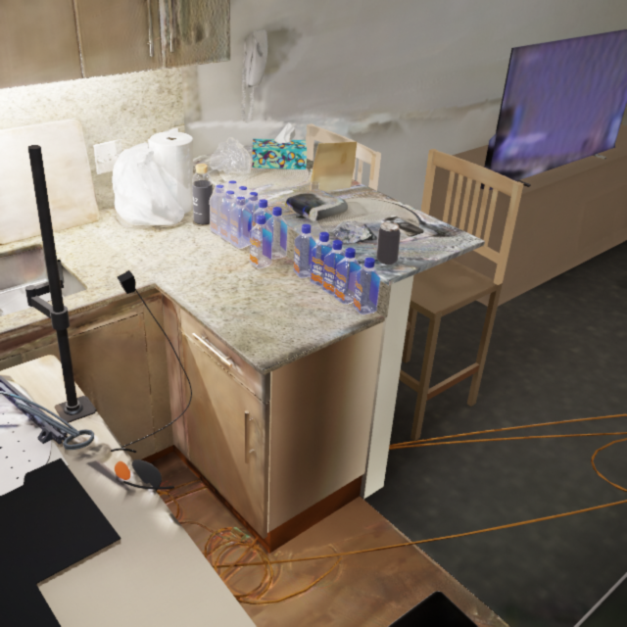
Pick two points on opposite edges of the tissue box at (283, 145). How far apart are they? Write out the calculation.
Actual span ≈ 21.8 cm
Endpoints: (252, 145), (306, 145)
Apparent span = 306 − 252 = 54 px
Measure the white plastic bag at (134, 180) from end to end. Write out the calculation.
Actual span ≈ 29.3 cm
Endpoints: (120, 152), (157, 225)
Apparent span = √((157 − 120)² + (225 − 152)²) = 82 px
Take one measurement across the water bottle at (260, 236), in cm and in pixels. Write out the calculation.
Actual span ≈ 18.2 cm
Endpoints: (260, 214), (260, 268)
Apparent span = 268 − 214 = 54 px
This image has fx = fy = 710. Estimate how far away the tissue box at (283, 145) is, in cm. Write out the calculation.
Depth = focal length × actual span / apparent span = 710 × 21.8 / 54 = 286.6 cm
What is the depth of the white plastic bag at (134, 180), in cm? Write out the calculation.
Depth = focal length × actual span / apparent span = 710 × 29.3 / 82 = 253.7 cm
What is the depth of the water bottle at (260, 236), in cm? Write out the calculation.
Depth = focal length × actual span / apparent span = 710 × 18.2 / 54 = 239.3 cm
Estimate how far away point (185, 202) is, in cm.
272.0
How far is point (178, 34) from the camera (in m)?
2.289
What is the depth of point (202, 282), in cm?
230.3
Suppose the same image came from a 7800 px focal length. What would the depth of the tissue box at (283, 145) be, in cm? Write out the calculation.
Depth = focal length × actual span / apparent span = 7800 × 21.8 / 54 = 3148.9 cm
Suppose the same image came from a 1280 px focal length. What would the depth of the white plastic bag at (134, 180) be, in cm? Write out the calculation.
Depth = focal length × actual span / apparent span = 1280 × 29.3 / 82 = 457.4 cm
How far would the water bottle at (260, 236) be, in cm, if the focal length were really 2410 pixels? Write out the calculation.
Depth = focal length × actual span / apparent span = 2410 × 18.2 / 54 = 812.3 cm
